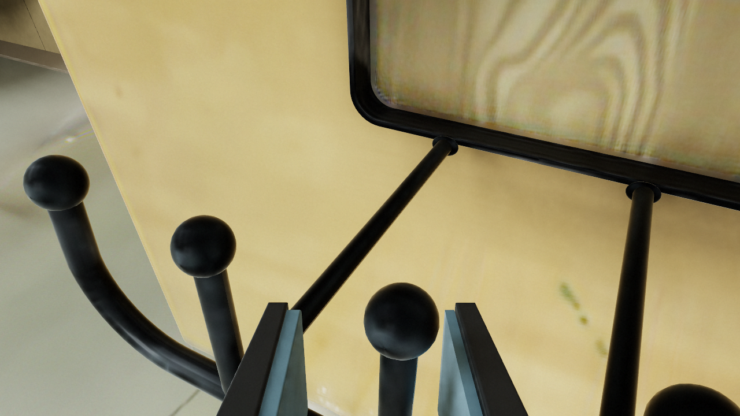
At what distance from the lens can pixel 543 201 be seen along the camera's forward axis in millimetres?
270

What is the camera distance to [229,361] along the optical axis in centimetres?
11.6

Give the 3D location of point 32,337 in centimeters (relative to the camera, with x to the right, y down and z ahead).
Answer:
(-51.7, 19.9, 74.4)

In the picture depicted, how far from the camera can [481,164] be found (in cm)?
27.5

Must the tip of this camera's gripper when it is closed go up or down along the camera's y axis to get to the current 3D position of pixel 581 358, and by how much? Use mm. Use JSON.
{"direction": "down", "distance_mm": 65}

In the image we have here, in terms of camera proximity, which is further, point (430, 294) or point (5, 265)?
point (5, 265)

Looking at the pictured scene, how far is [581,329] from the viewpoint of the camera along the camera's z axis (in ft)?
1.006

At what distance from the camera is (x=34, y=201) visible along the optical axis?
11.4 cm

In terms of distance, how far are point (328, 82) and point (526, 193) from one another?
13.4cm

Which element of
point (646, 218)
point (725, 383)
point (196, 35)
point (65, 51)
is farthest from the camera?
point (65, 51)

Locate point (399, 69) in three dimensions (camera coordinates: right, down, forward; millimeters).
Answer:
(15, -71, 250)

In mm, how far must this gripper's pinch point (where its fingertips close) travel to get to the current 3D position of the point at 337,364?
388

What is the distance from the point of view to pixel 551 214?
0.272 metres

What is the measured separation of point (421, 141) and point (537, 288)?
11.9 centimetres

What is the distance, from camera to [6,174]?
1.117m

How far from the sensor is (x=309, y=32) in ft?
0.926

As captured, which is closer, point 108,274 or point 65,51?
point 108,274

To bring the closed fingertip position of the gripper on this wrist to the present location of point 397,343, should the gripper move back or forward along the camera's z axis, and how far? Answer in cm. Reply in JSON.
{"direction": "back", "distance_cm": 3.2}

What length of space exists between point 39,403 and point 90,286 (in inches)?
27.09

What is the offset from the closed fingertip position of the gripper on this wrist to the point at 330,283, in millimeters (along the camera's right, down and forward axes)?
(-13, -10, 48)

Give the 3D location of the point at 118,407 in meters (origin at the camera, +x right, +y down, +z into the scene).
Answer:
(-0.335, 0.266, 0.649)

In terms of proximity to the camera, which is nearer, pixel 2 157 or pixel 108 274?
pixel 108 274

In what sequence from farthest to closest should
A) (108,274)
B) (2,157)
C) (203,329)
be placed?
(2,157)
(203,329)
(108,274)

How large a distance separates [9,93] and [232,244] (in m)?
1.784

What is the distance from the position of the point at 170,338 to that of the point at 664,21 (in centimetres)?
20.5

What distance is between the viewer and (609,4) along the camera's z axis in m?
0.190
